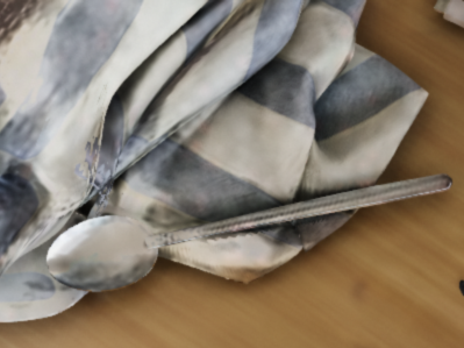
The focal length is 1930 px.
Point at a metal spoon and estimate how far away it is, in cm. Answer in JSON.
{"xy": [78, 249], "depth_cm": 72.3}
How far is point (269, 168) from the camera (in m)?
0.726
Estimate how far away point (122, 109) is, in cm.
71.2
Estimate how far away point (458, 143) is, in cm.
75.0
